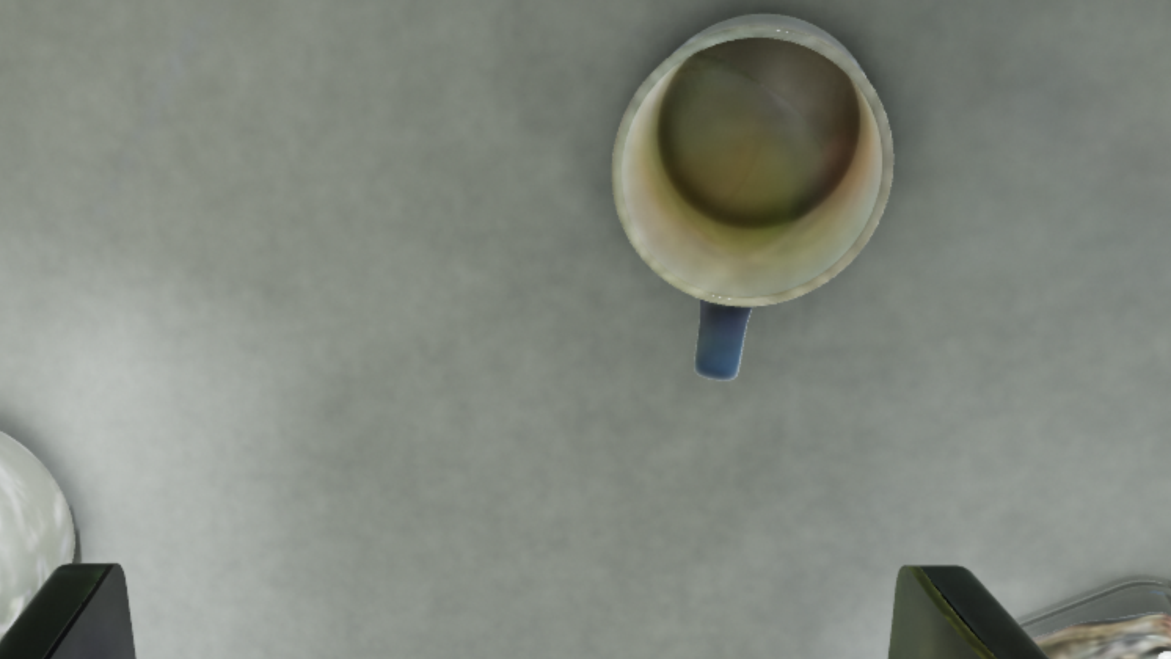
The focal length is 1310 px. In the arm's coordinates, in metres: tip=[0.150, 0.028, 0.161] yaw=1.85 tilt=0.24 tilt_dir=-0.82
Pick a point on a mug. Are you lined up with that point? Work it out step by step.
Mug: pixel (729, 121)
Where the gripper would land: (645, 257)
Gap right in the image ≈ 0.015 m
Gap up in the image ≈ 0.022 m
Image right, in the arm's axes = (cos(yaw), sin(yaw)) = (cos(1.85), sin(1.85)) = (-0.276, 0.961)
Image up, in the arm's axes = (-sin(yaw), cos(yaw)) = (-0.961, -0.276)
Move = gap right × image right + gap up × image up = 0.015 × (-0.276, 0.961) + 0.022 × (-0.961, -0.276) = (-0.025, 0.008) m
Target = tip + move = (0.150, 0.028) + (-0.025, 0.008) = (0.125, 0.036) m
Length of the move = √((-0.025)² + 0.008²) = 0.026 m
Lined up (within 0.02 m)? 0.026 ≥ 0.02, so no
